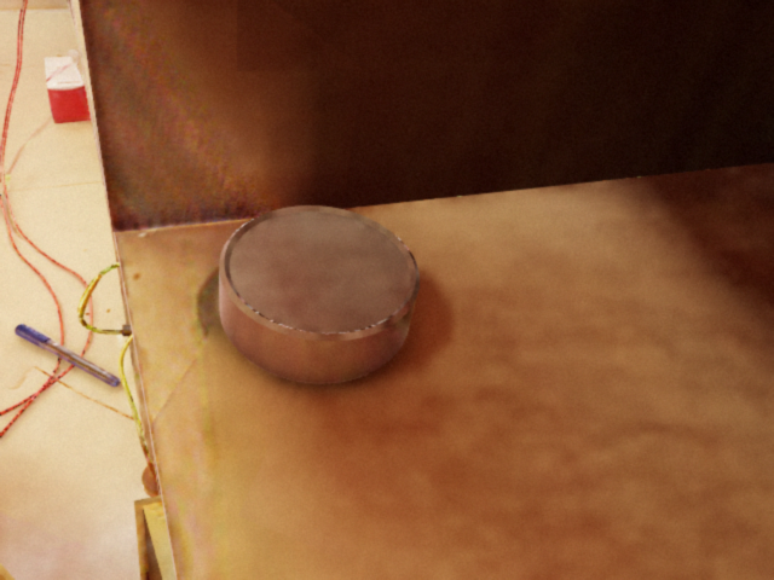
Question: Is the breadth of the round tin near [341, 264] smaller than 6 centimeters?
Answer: No

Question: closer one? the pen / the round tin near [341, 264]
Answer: The round tin is closest.

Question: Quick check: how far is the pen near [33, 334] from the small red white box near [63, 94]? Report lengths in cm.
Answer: My estimate is 48.5 centimeters.

